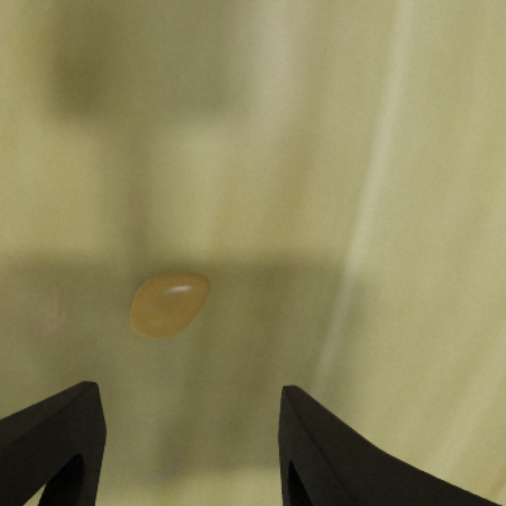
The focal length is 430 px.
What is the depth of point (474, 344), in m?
0.108
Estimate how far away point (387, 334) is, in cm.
10.5
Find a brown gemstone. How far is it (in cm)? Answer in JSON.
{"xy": [174, 309], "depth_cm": 9.3}
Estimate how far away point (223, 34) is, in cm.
8.5
